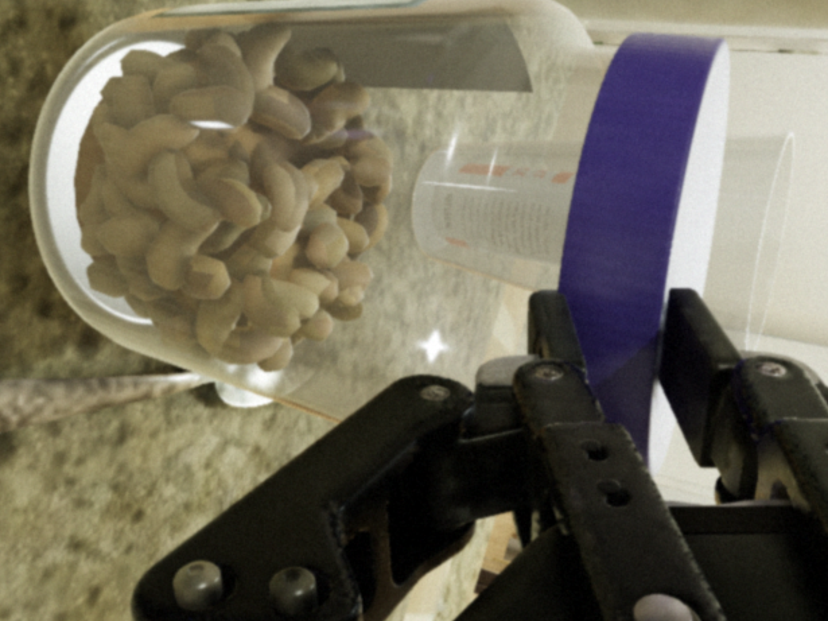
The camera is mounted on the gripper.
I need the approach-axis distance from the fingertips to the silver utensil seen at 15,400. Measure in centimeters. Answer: Still 5.2cm.
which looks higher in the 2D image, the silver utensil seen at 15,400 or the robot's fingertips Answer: The robot's fingertips are higher in the 2D image.
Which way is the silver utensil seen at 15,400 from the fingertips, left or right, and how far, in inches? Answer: Should be 6.5in left.
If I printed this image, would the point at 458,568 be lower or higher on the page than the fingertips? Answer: In the image, the point at 458,568 appears lower than the fingertips.
